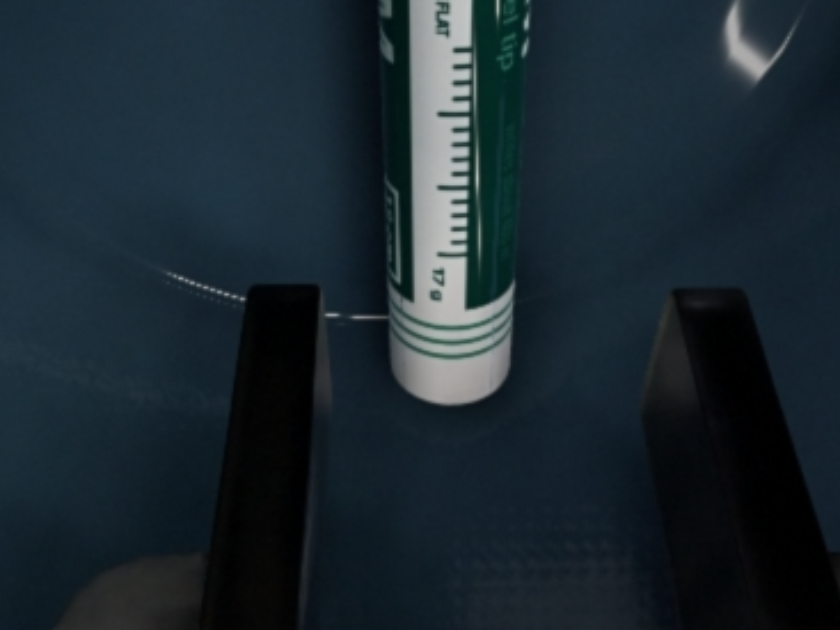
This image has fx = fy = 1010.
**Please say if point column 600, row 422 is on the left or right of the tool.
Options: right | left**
right

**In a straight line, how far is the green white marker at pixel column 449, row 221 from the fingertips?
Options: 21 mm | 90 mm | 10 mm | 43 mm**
21 mm

